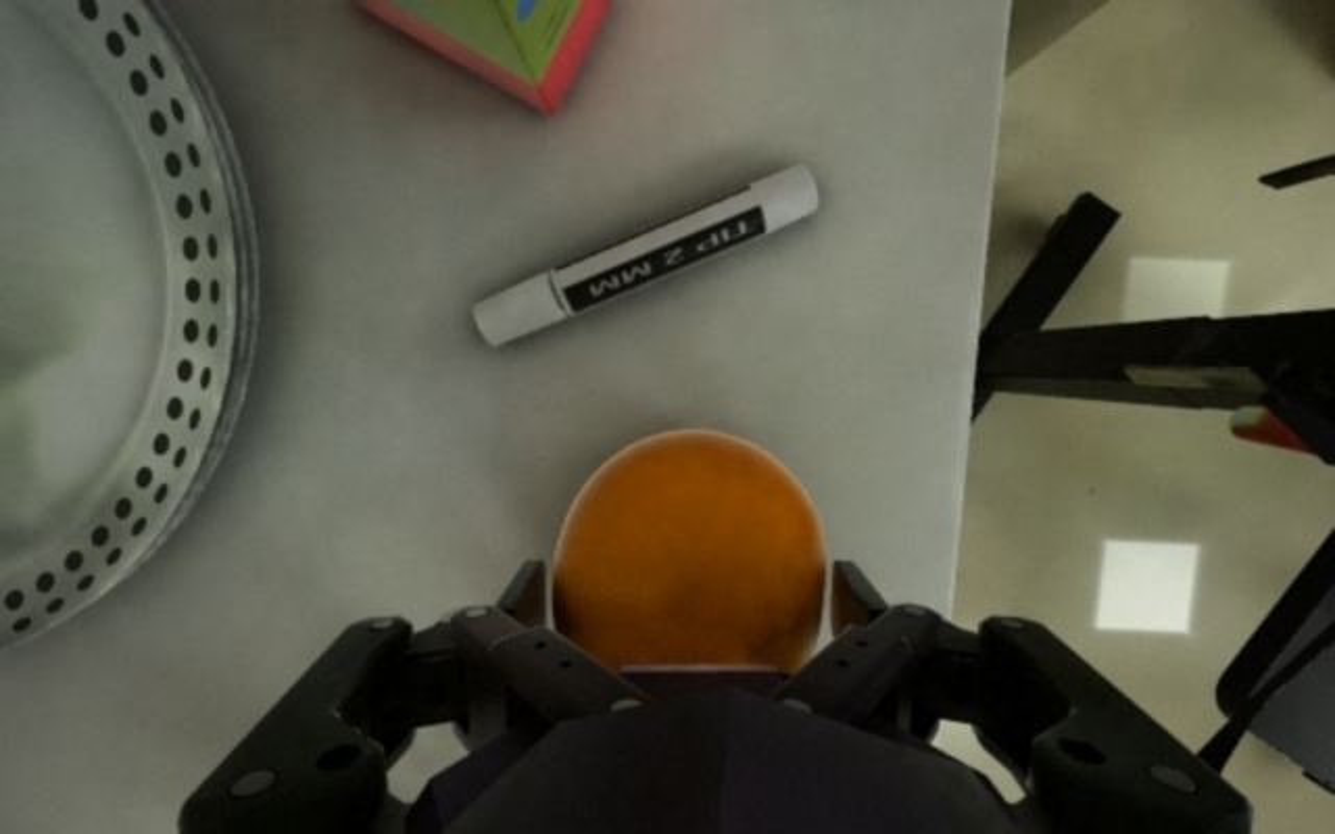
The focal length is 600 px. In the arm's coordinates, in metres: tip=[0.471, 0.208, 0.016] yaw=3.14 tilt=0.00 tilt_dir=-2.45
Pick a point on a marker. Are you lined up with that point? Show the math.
Marker: at (726, 219)
Spot straight below the gripper: (684, 549)
Offset right in the picture ≈ 0.013 m
Offset up in the picture ≈ 0.115 m
Picture right, in the arm's axes = (cos(yaw), sin(yaw)) = (cos(3.14), sin(3.14)) = (-1.000, 0.002)
Picture up, in the arm's axes = (-sin(yaw), cos(yaw)) = (-0.002, -1.000)
Move = offset right × picture right + offset up × picture up = 0.013 × (-1.000, 0.002) + 0.115 × (-0.002, -1.000) = (-0.013, -0.115) m
Goal = tip + move = (0.471, 0.208) + (-0.013, -0.115) = (0.458, 0.093) m
Length of the move = √((-0.013)² + (-0.115)²) = 0.116 m
Lined up (within 0.02 m)? 0.116 ≥ 0.02, so no
